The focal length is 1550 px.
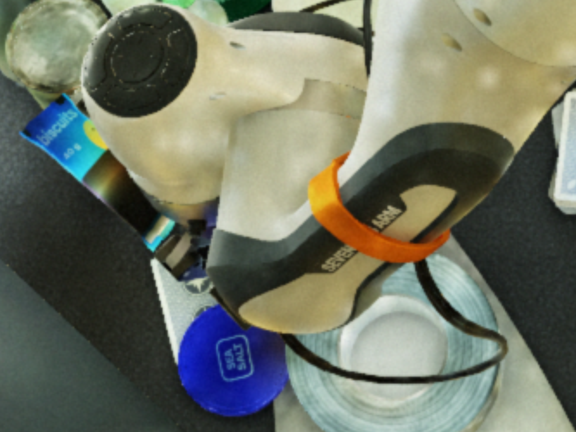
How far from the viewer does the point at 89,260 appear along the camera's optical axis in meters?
1.222

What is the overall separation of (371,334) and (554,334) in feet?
0.448

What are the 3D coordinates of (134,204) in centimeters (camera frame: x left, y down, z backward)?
(11.2, -0.8, -114.4)

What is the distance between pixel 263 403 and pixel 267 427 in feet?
0.060

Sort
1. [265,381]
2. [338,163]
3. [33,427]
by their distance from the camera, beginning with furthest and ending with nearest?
[33,427] → [265,381] → [338,163]

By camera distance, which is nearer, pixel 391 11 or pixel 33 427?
pixel 391 11

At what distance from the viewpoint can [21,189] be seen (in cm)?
125.1

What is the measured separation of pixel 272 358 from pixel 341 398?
0.081 m

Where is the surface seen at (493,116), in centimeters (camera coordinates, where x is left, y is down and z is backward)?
(-9.4, -4.5, -70.5)

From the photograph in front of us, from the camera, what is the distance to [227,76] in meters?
0.861

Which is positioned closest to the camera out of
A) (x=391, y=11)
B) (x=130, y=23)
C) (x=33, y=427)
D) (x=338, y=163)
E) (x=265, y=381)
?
(x=391, y=11)

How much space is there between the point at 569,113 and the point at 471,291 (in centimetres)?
16.9

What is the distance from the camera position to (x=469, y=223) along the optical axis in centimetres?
118.0

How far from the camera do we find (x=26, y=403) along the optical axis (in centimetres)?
148.8

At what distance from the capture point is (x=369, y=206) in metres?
0.754

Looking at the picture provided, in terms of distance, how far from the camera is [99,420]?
147.1 cm

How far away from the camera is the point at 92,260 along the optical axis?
4.009 ft

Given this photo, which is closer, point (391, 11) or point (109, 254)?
point (391, 11)

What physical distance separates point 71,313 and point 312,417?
0.223 metres

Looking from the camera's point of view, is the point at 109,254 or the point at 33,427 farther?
the point at 33,427

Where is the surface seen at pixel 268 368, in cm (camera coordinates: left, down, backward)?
(1.4, 11.4, -116.4)

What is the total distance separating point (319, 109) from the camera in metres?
0.869

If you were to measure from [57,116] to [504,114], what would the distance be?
21.45 inches
